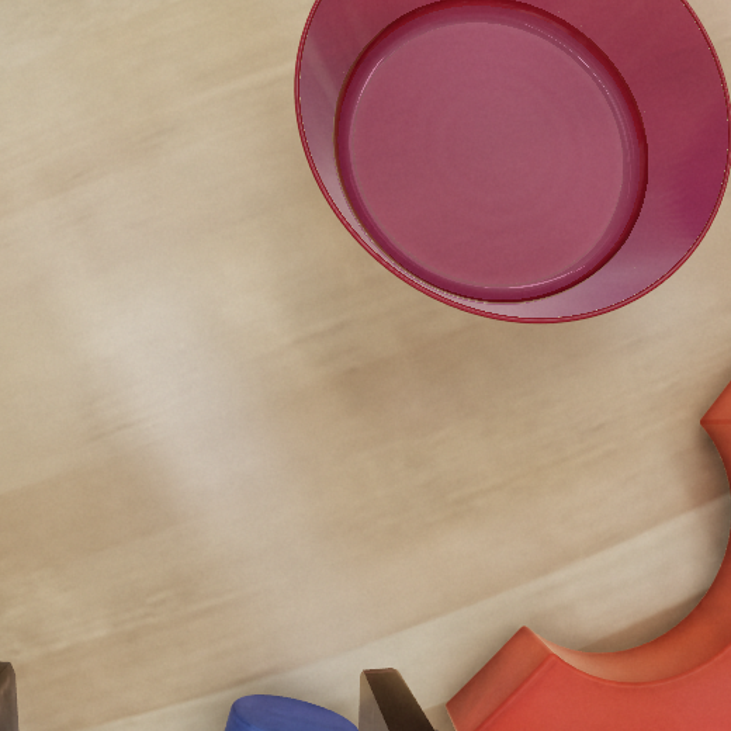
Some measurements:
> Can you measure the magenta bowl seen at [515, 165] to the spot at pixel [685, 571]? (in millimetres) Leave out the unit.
136
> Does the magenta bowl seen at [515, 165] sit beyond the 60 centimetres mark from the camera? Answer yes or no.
no
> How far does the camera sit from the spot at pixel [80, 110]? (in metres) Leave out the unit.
0.255
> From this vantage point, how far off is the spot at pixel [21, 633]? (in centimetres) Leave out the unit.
24.3
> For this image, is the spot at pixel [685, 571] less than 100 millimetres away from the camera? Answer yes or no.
no
